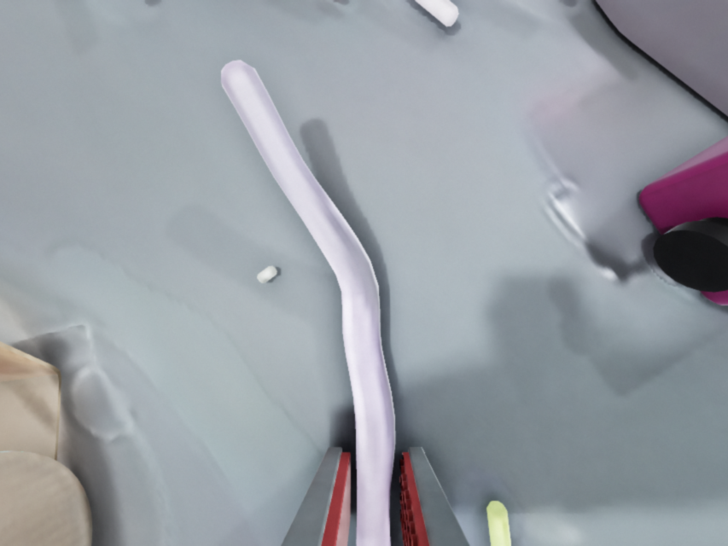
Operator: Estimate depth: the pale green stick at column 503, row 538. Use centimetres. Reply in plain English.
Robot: I'd estimate 9.2 centimeters.
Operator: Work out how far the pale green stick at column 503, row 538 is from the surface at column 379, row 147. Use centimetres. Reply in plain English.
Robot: My estimate is 14.0 centimeters.
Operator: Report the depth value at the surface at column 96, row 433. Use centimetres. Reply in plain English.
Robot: About 10.6 centimeters from the camera.
